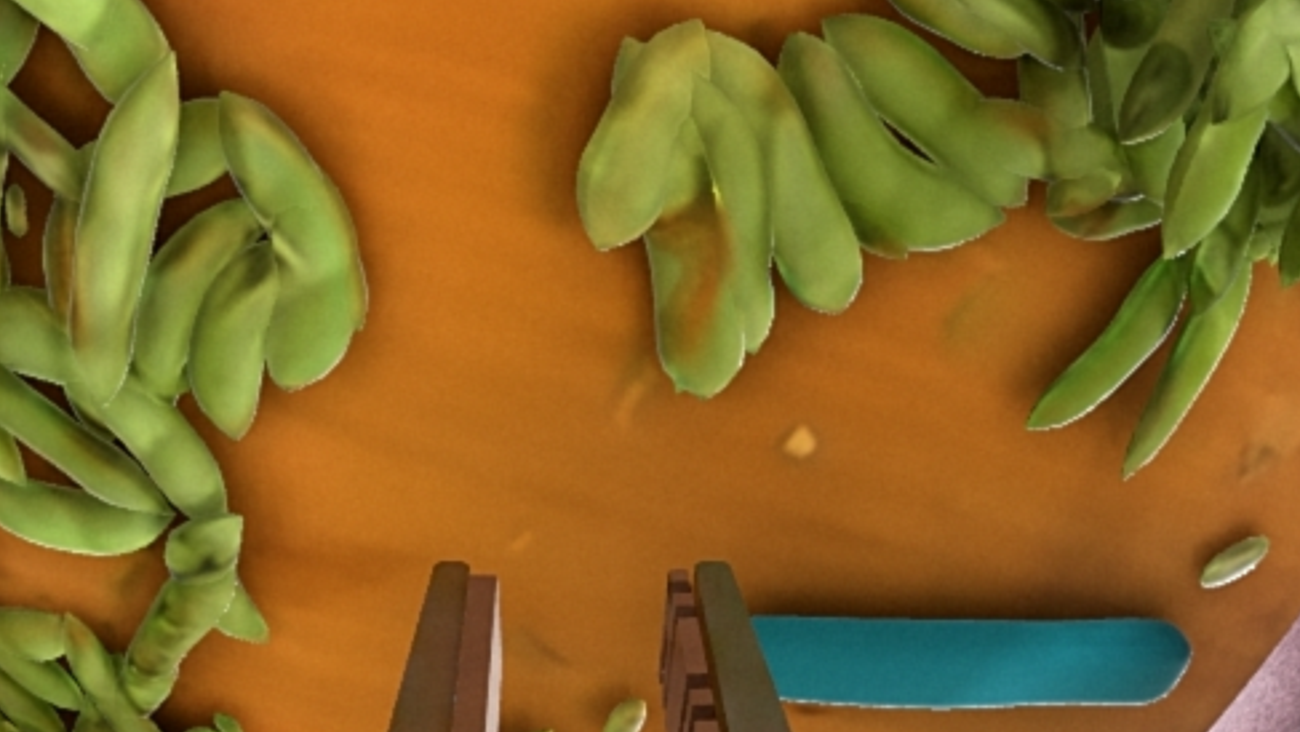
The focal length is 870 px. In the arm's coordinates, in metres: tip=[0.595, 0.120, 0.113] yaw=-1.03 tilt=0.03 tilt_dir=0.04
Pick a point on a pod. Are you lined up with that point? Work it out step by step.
Pod: pixel (54, 444)
Spot straight below the gripper: (568, 425)
Error right in the image ≈ -0.086 m
Error up in the image ≈ 0.001 m
Image right, in the arm's axes = (cos(yaw), sin(yaw)) = (cos(-1.03), sin(-1.03)) = (0.515, -0.857)
Image up, in the arm's axes = (-sin(yaw), cos(yaw)) = (0.857, 0.515)
Move = error right · image right + error up · image up = -0.086 · (0.515, -0.857) + 0.001 · (0.857, 0.515) = (-0.043, 0.074) m
New position = tip + move = (0.595, 0.120) + (-0.043, 0.074) = (0.552, 0.194) m
Distance to move = √((-0.043)² + 0.074²) = 0.086 m
Lined up (within 0.02 m)? 0.086 ≥ 0.02, so no
